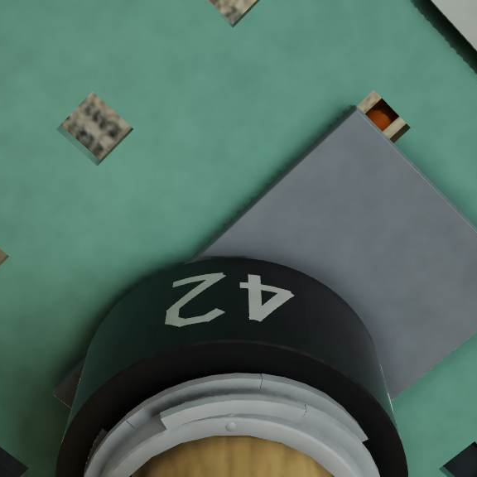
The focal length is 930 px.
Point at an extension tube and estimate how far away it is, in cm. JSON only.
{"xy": [233, 382], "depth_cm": 12.0}
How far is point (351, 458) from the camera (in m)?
0.121
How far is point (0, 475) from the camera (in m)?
0.268
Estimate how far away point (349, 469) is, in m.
0.118
